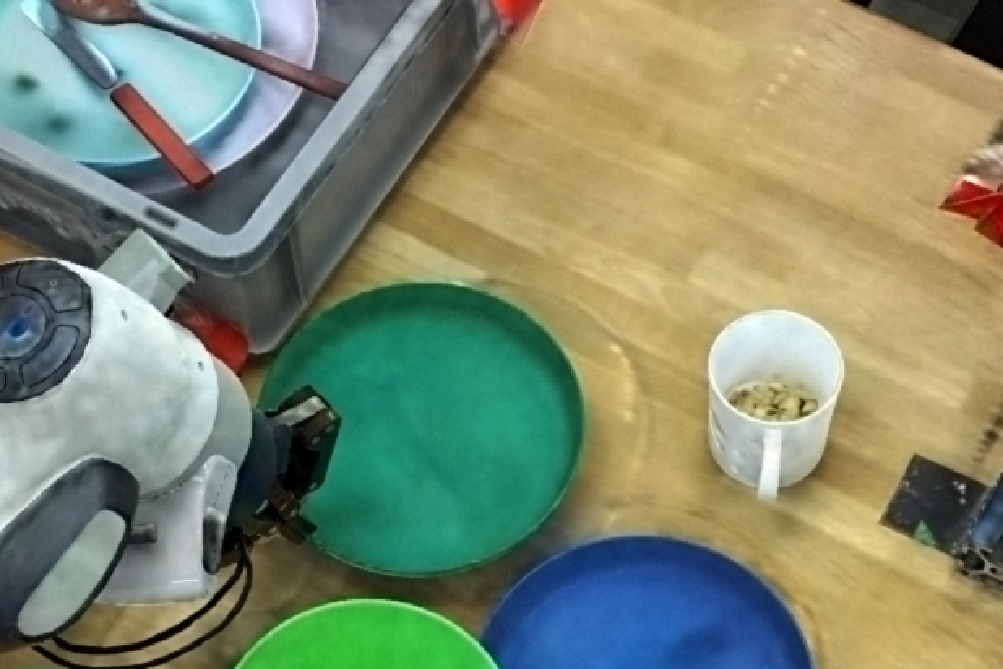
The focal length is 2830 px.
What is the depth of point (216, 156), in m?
1.695
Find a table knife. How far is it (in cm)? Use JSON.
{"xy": [190, 164], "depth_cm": 166.5}
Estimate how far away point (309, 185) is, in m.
1.569
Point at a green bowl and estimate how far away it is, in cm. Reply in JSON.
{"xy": [380, 632], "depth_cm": 149.9}
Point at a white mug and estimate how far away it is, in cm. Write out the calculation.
Location: (740, 440)
Edge pixels: (775, 310), (775, 496)
Size in the image = 496 - 310 = 186 px
True size ≈ 10.5 cm
Depth = focal length × true size / size in the image = 2830 × 10.5 / 186 = 159.8 cm
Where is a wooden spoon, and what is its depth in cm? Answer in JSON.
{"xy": [154, 20], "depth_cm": 173.3}
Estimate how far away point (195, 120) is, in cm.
171.5
